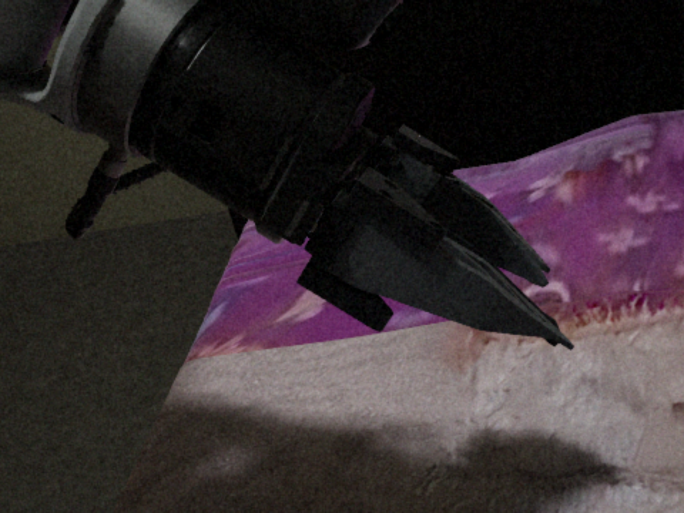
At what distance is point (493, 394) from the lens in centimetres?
52.5

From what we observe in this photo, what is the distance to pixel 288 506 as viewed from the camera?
47.3 centimetres

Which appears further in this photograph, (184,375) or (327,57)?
(327,57)

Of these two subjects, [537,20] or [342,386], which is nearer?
[342,386]

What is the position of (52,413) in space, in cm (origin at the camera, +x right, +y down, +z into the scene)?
(-59.1, 32.1, 158.8)

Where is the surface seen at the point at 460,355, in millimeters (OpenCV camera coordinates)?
(89, 74, 571)

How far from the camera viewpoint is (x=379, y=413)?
53.2cm

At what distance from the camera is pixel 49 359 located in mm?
1791

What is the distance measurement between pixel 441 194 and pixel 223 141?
0.374 feet

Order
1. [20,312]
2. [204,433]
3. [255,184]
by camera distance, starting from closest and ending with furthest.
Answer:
[255,184] < [204,433] < [20,312]

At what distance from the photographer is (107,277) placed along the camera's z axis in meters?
2.133

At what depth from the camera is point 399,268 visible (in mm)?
241

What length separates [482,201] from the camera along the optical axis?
34.5 cm

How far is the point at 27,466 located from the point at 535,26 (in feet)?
4.187

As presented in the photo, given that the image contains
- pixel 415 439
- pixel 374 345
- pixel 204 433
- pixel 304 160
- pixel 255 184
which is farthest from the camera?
pixel 374 345

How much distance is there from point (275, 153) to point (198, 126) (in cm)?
3.2

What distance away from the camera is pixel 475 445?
0.482m

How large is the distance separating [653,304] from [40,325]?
1.713m

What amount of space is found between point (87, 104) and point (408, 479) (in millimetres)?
297

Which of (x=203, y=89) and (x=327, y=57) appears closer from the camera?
(x=203, y=89)

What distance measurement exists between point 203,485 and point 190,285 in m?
1.497

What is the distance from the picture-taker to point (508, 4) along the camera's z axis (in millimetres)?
1472

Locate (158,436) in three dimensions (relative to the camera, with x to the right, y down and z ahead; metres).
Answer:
(-0.134, 0.132, 0.569)
